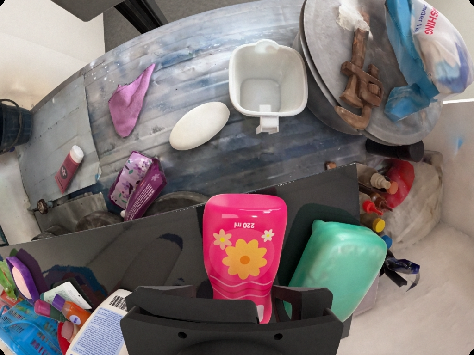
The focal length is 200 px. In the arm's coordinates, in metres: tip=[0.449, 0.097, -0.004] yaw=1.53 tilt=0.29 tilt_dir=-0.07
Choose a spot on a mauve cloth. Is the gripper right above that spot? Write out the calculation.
Mauve cloth: at (132, 104)
Where the gripper would land: (234, 274)
Error right in the image ≈ -0.242 m
Error up in the image ≈ 0.226 m
Image right, in the arm's axes = (cos(yaw), sin(yaw)) = (cos(1.53), sin(1.53)) = (0.041, 0.999)
Image up, in the arm's axes = (-sin(yaw), cos(yaw)) = (-0.999, 0.041)
Move = error right · image right + error up · image up = -0.242 · (0.041, 0.999) + 0.226 · (-0.999, 0.041) = (-0.236, -0.232) m
Target = tip + move = (0.449, 0.097) + (-0.236, -0.232) = (0.213, -0.135) m
Distance to move = √((-0.236)² + (-0.232)²) = 0.331 m
Lined up (within 0.02 m)? 0.331 ≥ 0.02, so no
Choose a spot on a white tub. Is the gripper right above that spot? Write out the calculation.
White tub: at (269, 76)
Where the gripper would land: (234, 274)
Error right in the image ≈ 0.060 m
Error up in the image ≈ 0.247 m
Image right, in the arm's axes = (cos(yaw), sin(yaw)) = (cos(1.53), sin(1.53)) = (0.041, 0.999)
Image up, in the arm's axes = (-sin(yaw), cos(yaw)) = (-0.999, 0.041)
Move = error right · image right + error up · image up = 0.060 · (0.041, 0.999) + 0.247 · (-0.999, 0.041) = (-0.244, 0.070) m
Target = tip + move = (0.449, 0.097) + (-0.244, 0.070) = (0.205, 0.167) m
Distance to move = √((-0.244)² + 0.070²) = 0.254 m
Lined up (within 0.02 m)? 0.254 ≥ 0.02, so no
